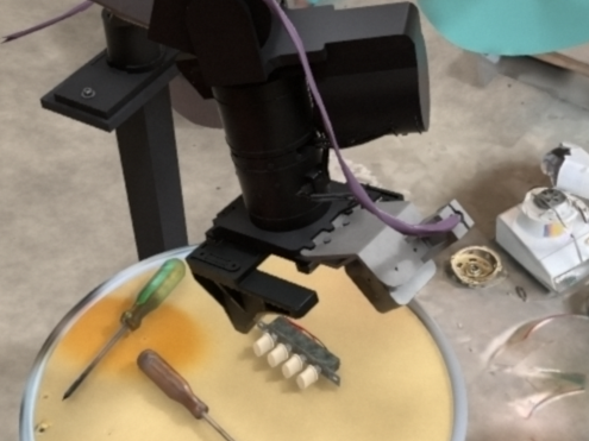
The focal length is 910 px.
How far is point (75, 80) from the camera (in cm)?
102.7
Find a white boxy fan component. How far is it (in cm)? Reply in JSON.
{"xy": [549, 247], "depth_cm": 160.5}
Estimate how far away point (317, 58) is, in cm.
50.3
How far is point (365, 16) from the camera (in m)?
0.513
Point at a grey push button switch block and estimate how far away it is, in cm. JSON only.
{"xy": [295, 344], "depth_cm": 80.8}
